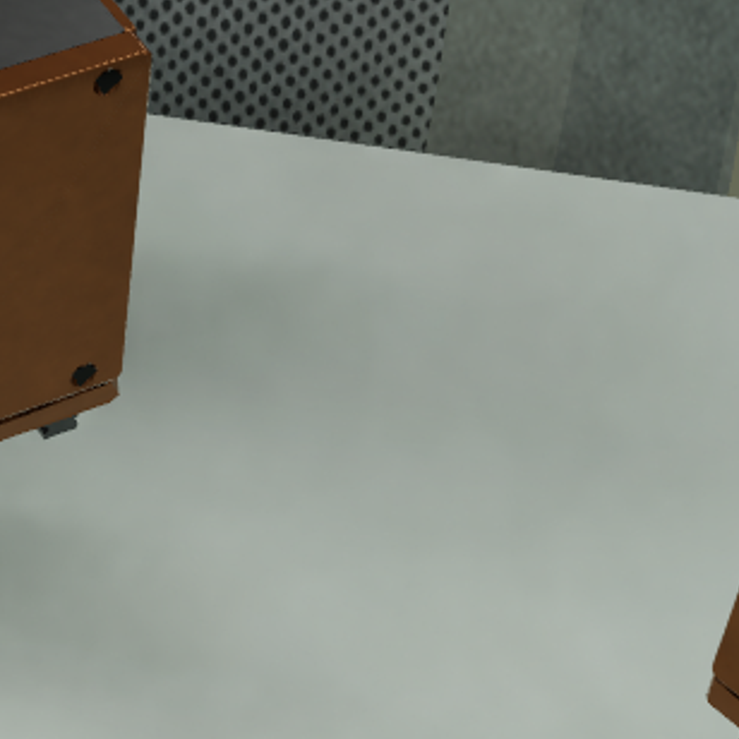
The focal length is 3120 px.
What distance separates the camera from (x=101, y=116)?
519mm

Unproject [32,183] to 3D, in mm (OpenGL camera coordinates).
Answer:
(-56, 31, -520)

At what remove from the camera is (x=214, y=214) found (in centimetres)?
74.7

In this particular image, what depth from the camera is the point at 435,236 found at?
0.754 m

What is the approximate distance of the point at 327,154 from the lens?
77.0cm

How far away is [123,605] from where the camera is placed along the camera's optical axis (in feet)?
2.138

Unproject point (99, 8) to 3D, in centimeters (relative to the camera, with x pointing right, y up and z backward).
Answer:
(-4.5, 6.0, -52.1)

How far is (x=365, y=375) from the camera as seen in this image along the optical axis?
71.5 centimetres

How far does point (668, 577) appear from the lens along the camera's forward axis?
684 millimetres

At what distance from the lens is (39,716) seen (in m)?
0.626

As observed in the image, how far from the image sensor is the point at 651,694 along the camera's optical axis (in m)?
0.658
